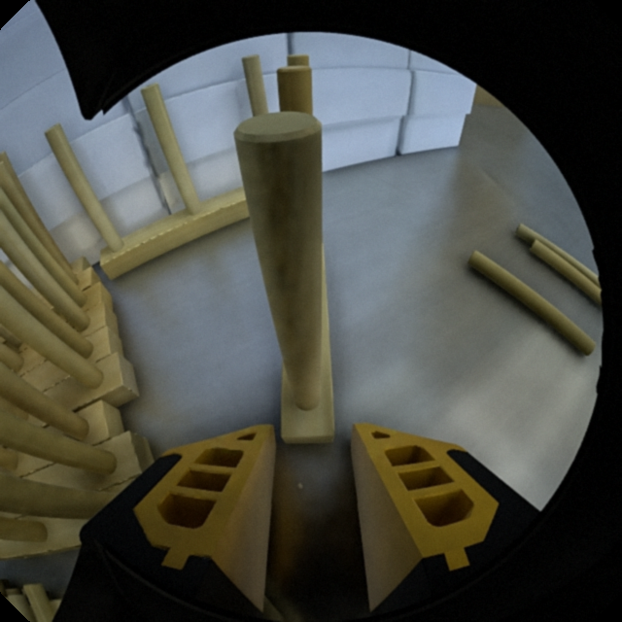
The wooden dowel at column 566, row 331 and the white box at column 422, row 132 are 206mm apart.
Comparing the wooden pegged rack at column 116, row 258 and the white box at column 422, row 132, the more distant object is the white box.
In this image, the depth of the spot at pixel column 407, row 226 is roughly 165mm.
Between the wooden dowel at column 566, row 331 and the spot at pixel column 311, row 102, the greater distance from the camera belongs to the wooden dowel at column 566, row 331.
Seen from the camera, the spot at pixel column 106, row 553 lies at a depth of 8mm.
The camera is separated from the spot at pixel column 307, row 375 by 65mm.
